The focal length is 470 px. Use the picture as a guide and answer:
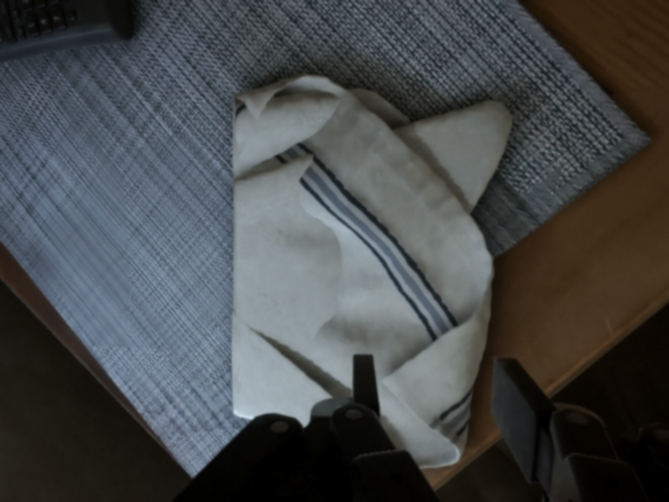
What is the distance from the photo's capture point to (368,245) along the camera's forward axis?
23.5 centimetres

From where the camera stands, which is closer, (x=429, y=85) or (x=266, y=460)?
(x=266, y=460)

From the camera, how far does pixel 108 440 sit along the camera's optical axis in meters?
0.393

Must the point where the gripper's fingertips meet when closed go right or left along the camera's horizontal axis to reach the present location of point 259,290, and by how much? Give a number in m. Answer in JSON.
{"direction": "left", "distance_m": 0.077}

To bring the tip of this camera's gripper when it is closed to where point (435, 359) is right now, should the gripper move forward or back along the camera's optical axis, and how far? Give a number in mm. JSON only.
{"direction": "forward", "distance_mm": 68}

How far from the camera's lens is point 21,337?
0.413 m

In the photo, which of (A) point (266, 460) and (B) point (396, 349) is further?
(B) point (396, 349)

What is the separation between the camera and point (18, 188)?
0.321m

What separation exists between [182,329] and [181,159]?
0.108m

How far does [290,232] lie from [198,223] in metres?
0.066

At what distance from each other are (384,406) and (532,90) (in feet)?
0.570

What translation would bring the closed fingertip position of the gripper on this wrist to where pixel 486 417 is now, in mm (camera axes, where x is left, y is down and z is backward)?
(-46, 42, -81)

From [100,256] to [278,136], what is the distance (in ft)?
0.513

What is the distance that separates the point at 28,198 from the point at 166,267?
11.7 centimetres

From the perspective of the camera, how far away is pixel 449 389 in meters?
0.235

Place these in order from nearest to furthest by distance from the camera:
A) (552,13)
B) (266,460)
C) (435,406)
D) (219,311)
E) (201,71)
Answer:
(266,460) → (552,13) → (435,406) → (201,71) → (219,311)

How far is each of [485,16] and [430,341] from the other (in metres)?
0.155

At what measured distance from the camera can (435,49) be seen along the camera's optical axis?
0.218m

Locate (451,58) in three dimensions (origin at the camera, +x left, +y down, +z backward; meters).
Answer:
(-0.054, -0.089, -0.216)

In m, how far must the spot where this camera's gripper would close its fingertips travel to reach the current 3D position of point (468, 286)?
0.074

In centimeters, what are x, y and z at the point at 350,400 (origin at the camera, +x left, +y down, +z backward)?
(-0.5, 4.3, -13.4)

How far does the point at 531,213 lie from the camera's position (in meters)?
0.219

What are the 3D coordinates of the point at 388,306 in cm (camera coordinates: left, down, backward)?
(-2.8, 2.9, -24.0)

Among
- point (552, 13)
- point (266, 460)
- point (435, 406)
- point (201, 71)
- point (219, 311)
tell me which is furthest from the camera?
point (219, 311)

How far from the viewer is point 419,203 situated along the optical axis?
224mm

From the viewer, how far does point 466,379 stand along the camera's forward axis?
0.231 m

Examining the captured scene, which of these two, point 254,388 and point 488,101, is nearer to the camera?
point 488,101
